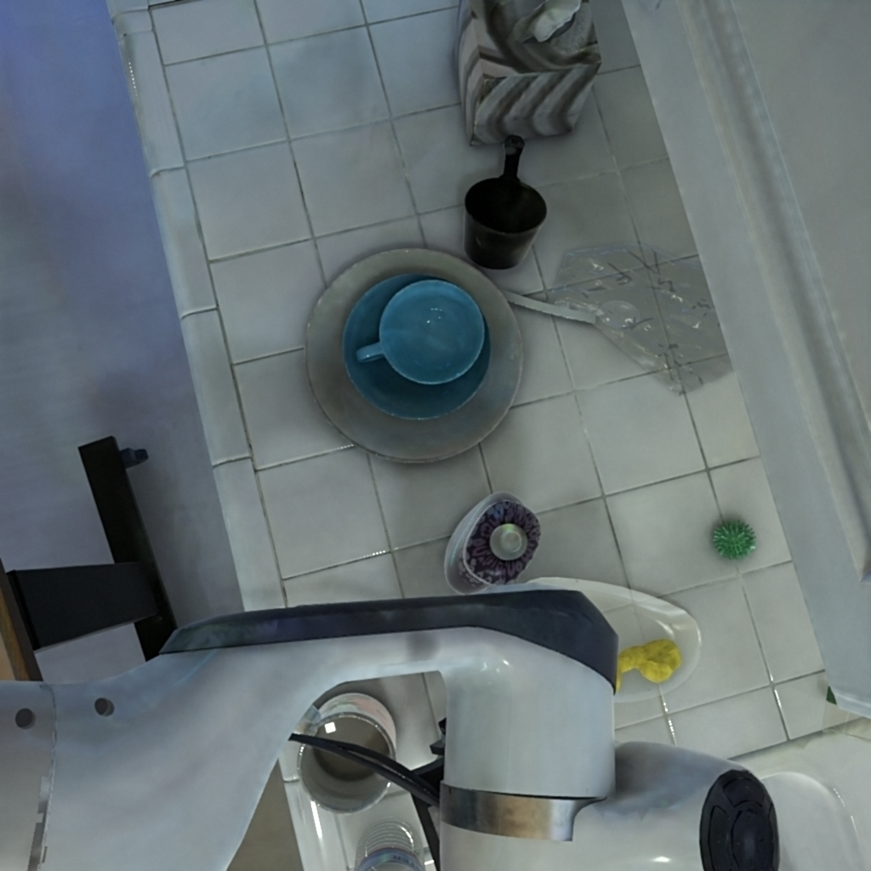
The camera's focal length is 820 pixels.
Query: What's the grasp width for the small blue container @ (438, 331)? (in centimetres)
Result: 10.1 centimeters wide.
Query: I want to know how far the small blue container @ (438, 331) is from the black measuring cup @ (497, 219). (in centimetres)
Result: Roughly 13.8 centimeters.
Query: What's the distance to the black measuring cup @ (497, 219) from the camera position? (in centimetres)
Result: Somewhere near 86.5 centimeters.
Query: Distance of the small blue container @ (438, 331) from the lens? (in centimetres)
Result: The camera is 84.0 centimeters from the small blue container @ (438, 331).
